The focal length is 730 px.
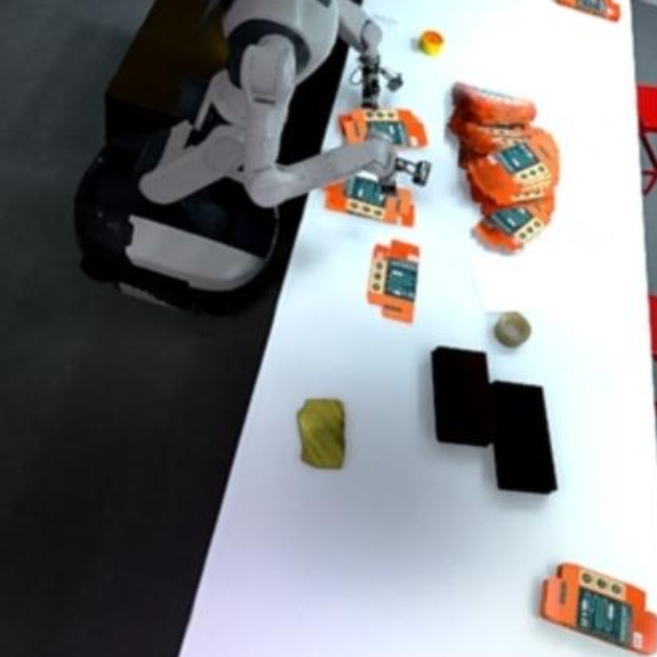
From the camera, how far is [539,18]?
315.2cm

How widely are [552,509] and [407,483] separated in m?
0.42

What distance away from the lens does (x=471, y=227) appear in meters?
2.44

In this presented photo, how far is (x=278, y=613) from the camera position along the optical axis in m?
1.70

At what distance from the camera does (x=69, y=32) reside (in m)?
3.42

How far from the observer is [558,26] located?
3.16 meters

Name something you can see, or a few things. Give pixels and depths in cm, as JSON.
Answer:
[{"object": "crumpled yellow scrap", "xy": [330, 445], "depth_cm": 191.8}]

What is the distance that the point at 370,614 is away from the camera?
1744 mm

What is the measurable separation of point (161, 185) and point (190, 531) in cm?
116.7

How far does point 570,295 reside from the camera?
94.39 inches

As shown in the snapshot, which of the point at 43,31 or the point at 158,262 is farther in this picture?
the point at 43,31

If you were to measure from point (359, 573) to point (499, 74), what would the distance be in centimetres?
205.0

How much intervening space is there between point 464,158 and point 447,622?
1543 mm

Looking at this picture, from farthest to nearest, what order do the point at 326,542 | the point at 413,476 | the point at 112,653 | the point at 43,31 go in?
the point at 43,31
the point at 112,653
the point at 413,476
the point at 326,542

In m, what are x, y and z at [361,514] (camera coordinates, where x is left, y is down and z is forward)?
(-0.083, 0.475, 1.861)

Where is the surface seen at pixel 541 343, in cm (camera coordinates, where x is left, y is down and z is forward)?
(-66.4, 4.7, 227.1)

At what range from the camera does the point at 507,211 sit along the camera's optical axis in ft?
8.12

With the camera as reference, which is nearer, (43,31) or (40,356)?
(40,356)
